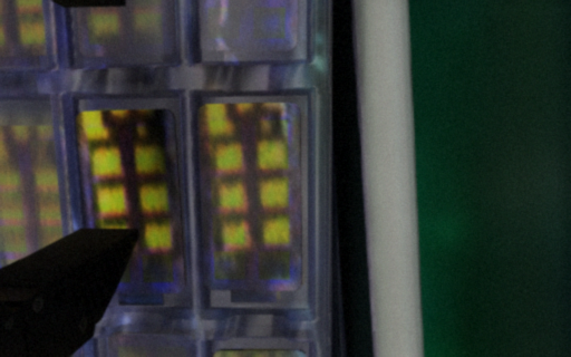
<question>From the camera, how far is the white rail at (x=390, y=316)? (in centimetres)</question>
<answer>32.5</answer>
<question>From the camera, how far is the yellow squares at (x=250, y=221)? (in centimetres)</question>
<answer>20.7</answer>
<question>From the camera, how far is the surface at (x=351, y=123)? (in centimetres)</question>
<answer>31.4</answer>
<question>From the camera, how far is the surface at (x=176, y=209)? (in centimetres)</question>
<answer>20.9</answer>
